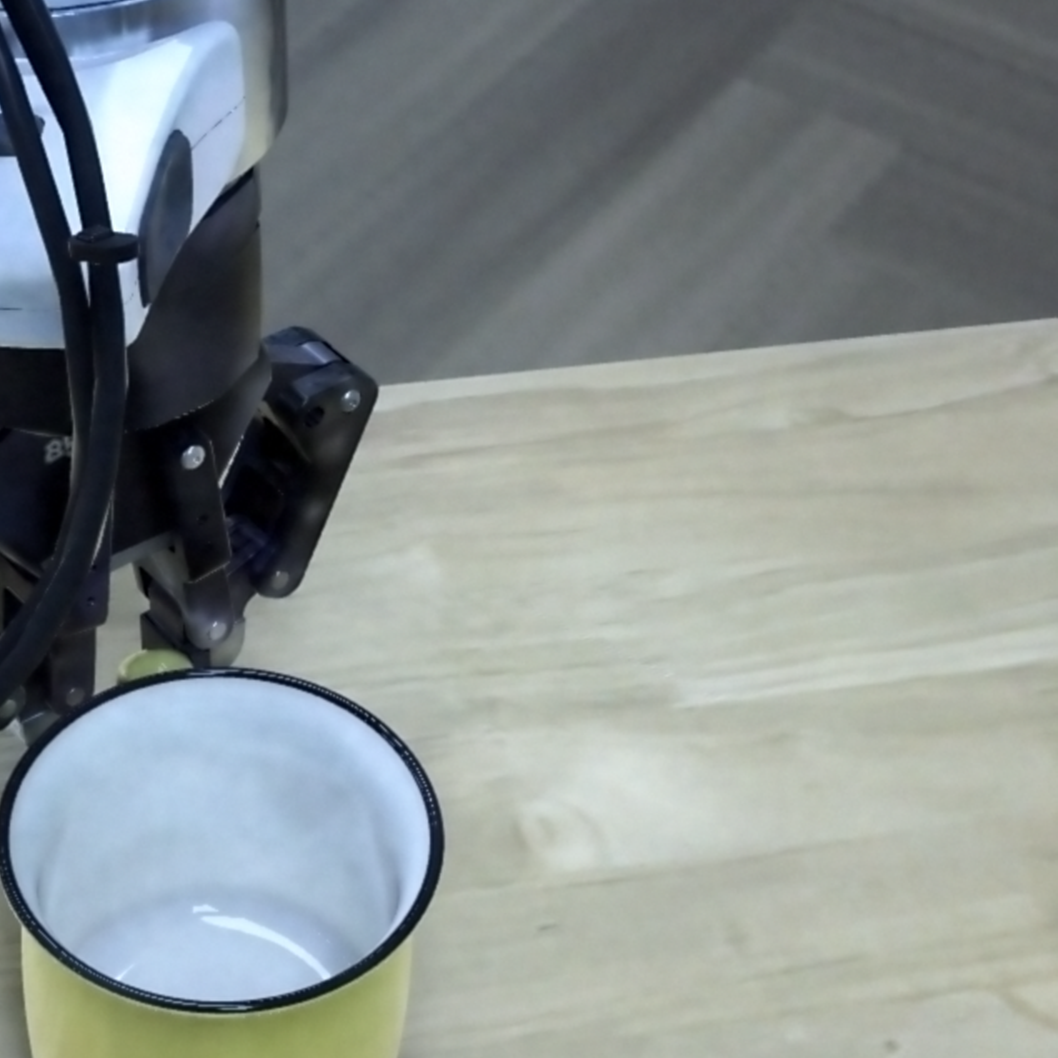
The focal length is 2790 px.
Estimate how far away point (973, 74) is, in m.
2.118
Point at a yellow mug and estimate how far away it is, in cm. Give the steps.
Position in the image: (307, 843)
Edge pixels: (0, 879), (409, 978)
Apparent size = √((409 - 0)² + (978 - 879)²) = 421 px
Physical size ≈ 9.2 cm
Distance = focal length × physical size / apparent size = 2790 × 9.2 / 421 = 61.0 cm
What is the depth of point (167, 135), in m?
0.500
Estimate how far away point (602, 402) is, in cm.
82.1
